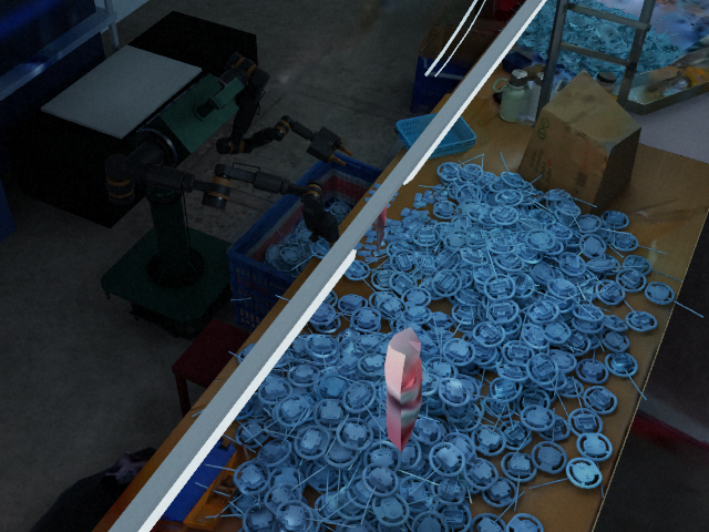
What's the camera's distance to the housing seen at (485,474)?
The camera is 2.60 metres from the housing seen at (485,474).
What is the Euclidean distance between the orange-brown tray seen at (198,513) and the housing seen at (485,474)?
Roughly 0.81 metres in a straight line.
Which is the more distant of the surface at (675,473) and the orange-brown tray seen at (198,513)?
The surface at (675,473) is further.
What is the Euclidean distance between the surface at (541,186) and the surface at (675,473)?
Estimated: 1.24 metres.
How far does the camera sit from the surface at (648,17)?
Roughly 3.41 metres.
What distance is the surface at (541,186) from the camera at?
That's 3.53 metres.
